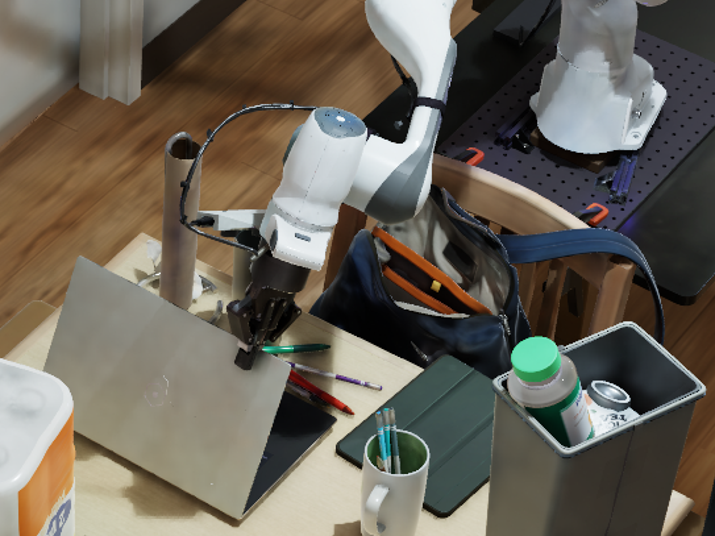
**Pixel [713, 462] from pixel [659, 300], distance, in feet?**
3.2

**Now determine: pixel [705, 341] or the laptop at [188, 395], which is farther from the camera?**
pixel [705, 341]

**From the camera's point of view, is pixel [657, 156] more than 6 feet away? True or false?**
true

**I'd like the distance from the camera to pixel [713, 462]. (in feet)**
16.6

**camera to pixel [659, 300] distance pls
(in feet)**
13.6

